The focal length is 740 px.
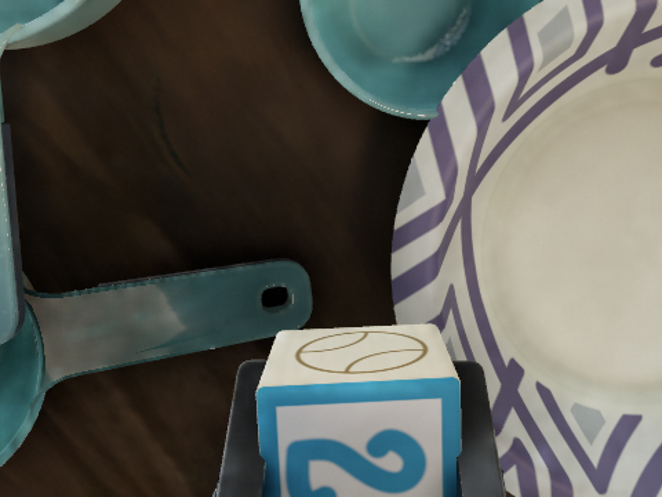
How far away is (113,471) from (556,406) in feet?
0.455

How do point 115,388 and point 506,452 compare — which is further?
point 115,388

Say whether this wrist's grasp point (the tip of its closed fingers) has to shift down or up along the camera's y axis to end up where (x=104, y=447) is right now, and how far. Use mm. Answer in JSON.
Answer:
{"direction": "down", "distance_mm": 37}

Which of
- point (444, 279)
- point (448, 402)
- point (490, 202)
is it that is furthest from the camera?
point (490, 202)

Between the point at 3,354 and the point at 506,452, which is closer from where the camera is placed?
the point at 506,452

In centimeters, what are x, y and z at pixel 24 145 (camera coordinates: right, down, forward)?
(-9.0, -3.0, 21.8)

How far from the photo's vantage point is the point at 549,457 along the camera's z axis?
19.8 cm

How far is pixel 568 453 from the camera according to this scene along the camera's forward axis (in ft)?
0.666

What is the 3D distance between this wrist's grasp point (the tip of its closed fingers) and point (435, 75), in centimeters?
10.5

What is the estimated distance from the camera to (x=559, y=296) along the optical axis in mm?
220

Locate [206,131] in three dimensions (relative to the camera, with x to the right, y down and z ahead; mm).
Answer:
(-36, -34, 216)

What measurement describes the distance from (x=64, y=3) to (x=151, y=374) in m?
0.116

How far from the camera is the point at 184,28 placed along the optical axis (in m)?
0.211

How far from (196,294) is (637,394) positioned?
13.6 cm

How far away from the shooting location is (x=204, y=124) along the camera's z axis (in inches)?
8.49

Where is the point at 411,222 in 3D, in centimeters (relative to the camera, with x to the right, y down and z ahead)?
(2.0, -0.6, 18.3)

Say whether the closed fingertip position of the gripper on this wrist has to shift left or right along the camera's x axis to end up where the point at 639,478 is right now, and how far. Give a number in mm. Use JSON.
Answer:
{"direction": "right", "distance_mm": 80}

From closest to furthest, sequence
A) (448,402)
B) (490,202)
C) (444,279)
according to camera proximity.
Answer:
(448,402) → (444,279) → (490,202)

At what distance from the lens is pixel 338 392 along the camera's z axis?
0.351ft

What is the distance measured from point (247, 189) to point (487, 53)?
0.265 ft

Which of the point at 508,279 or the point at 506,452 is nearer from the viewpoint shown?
the point at 506,452

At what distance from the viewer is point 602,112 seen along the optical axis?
0.211 meters

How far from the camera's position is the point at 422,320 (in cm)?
18.7

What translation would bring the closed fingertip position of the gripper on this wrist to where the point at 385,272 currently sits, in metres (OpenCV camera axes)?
(0.011, -0.019, 0.090)

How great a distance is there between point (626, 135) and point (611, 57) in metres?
0.028

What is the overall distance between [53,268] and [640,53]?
179 millimetres

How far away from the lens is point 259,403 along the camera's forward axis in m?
0.108
